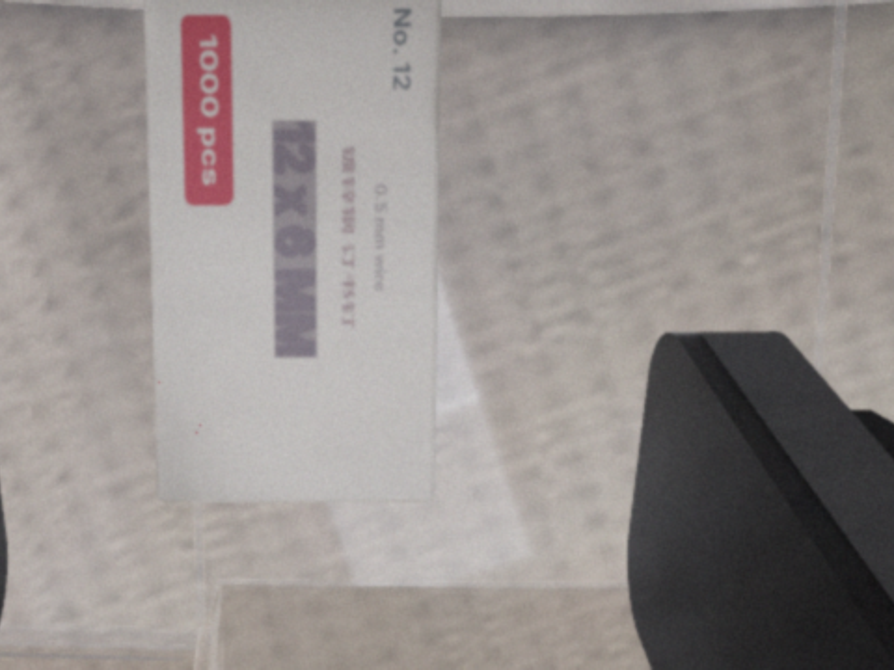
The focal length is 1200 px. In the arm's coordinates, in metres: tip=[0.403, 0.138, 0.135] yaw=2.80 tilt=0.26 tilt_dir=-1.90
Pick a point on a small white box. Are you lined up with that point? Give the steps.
Small white box: pixel (276, 376)
Going straight down, the gripper lands at: (322, 349)
Offset right in the image ≈ -0.004 m
Offset up in the image ≈ -0.003 m
Image right, in the arm's axes = (cos(yaw), sin(yaw)) = (cos(2.80), sin(2.80)) = (-0.942, 0.335)
Image up, in the arm's axes = (-sin(yaw), cos(yaw)) = (-0.335, -0.942)
Move = offset right × image right + offset up × image up = -0.004 × (-0.942, 0.335) + (-0.003) × (-0.335, -0.942) = (0.005, 0.001) m
Goal = tip + move = (0.403, 0.138) + (0.005, 0.001) = (0.408, 0.139) m
Length of the move = √(0.005² + 0.001²) = 0.005 m
Lined up (within 0.02 m)? 0.005 < 0.02, so yes
